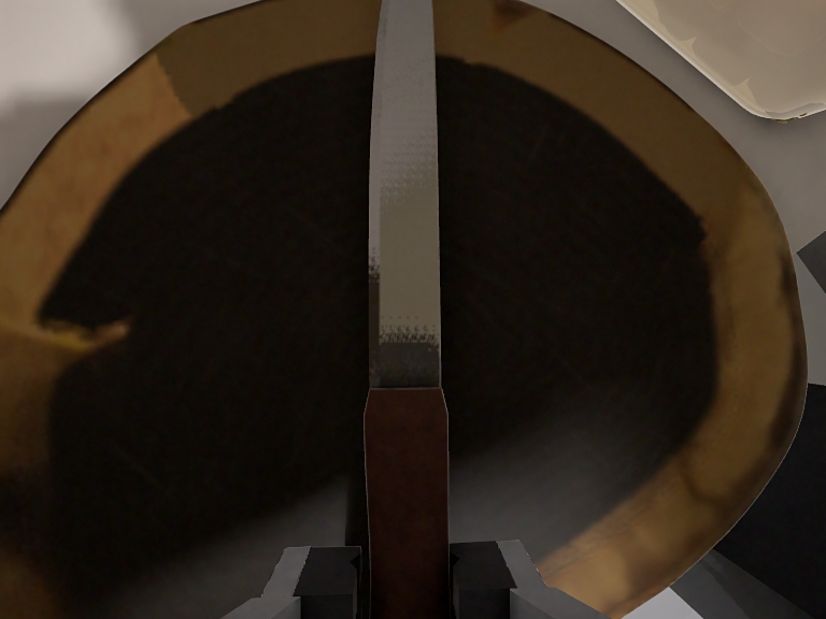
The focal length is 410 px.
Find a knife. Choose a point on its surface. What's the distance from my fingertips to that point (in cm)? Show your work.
Where the fingertips would meet: at (404, 575), depth: about 8.4 cm
Knife: at (399, 98), depth: about 8.1 cm
Ahead = object depth - fingertip depth = 8.1 - 8.4 = -0.3 cm
Right of the fingertips: about -0.1 cm
Down from the fingertips: about -9.6 cm
Total distance = sqrt(ahead^2 + right^2 + down^2) = sqrt((-0.3)^2 + (-0.1)^2 + (-9.6)^2) = 9.6 cm
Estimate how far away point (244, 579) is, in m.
0.11
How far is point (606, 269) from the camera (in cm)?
12.3
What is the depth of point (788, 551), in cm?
19.6
